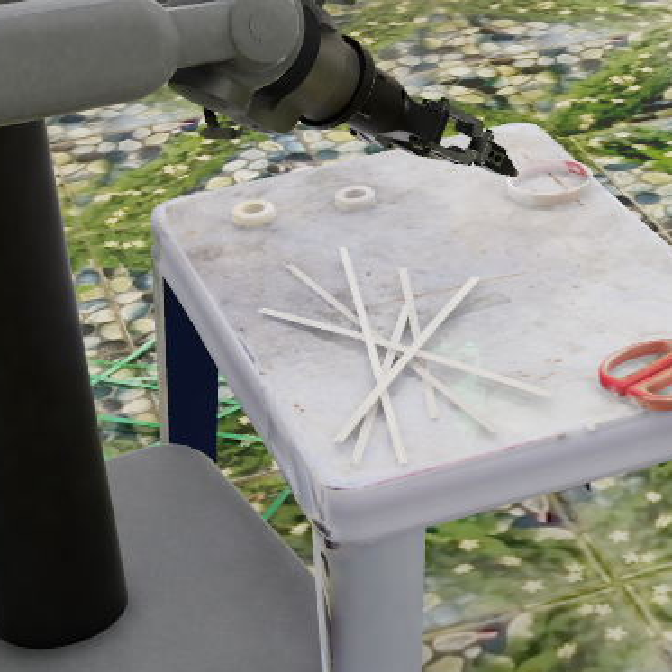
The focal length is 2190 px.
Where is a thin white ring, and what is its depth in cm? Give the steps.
Location: (557, 166)
Endpoints: (506, 181), (592, 181)
Apparent size = 592 - 506 = 86 px
Real size ≈ 9.3 cm
Distance from the camera = focal length · real size / apparent size = 2190 · 9.3 / 86 = 236.8 cm
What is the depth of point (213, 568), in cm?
209.5
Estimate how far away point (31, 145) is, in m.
1.814
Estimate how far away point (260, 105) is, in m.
1.541
